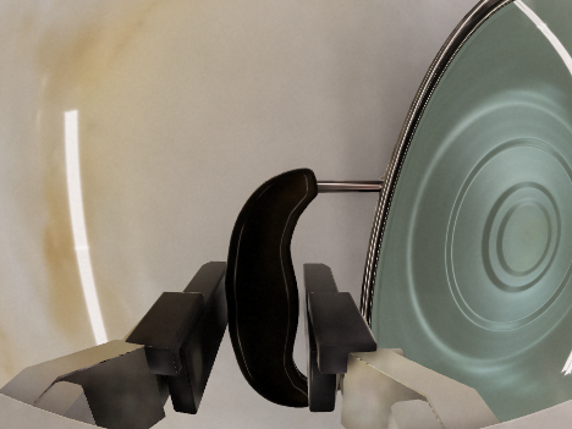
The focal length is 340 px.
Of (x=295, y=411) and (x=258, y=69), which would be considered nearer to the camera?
(x=258, y=69)

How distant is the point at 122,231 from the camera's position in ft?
0.614

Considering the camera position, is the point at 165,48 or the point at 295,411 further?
the point at 295,411

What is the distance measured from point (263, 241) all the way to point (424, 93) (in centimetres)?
6.4

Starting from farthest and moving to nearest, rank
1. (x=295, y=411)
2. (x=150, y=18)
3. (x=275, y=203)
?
1. (x=295, y=411)
2. (x=150, y=18)
3. (x=275, y=203)

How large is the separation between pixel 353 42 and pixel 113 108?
5.76 inches

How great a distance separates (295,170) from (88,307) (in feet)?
0.600

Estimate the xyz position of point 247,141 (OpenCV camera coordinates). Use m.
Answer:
(-0.021, -0.040, 0.180)

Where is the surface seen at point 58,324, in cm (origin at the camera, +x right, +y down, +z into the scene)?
(-16.4, 7.9, 19.6)

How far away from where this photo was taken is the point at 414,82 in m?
0.175

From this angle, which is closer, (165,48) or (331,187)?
(331,187)

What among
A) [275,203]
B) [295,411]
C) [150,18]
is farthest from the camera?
[295,411]

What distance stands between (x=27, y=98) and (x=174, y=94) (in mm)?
115

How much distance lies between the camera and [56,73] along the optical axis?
174 millimetres

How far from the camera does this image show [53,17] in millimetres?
169

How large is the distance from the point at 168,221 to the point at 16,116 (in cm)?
14.1

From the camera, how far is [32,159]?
18.1 centimetres

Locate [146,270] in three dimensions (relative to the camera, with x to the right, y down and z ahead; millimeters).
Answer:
(-84, 34, 190)

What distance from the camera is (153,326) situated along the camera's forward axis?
0.204 ft

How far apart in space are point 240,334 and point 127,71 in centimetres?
16.6

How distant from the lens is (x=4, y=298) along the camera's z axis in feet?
0.639

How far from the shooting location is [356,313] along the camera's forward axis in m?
0.067

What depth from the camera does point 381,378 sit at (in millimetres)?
48
